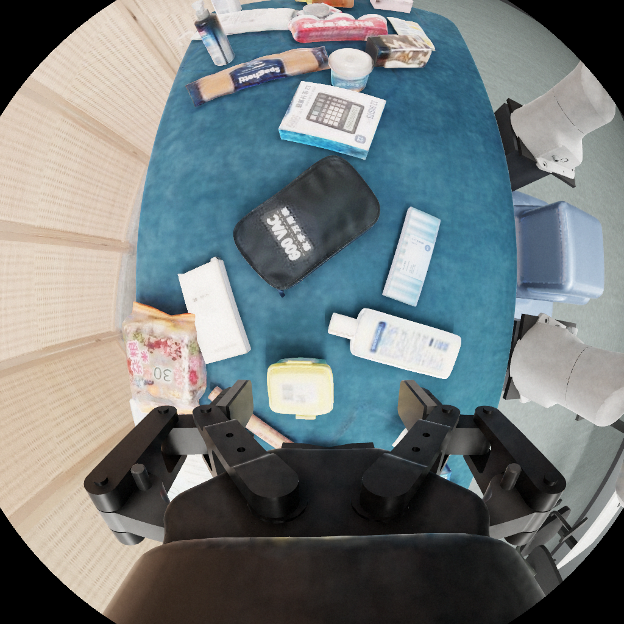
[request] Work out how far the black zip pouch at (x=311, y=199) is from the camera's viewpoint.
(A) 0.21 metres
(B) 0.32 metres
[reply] B
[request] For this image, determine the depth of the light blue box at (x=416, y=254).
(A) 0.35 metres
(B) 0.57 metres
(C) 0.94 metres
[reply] A
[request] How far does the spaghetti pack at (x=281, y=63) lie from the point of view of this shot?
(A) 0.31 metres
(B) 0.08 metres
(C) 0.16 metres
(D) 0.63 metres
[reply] A
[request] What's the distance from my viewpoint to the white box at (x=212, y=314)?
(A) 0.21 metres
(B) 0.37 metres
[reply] B
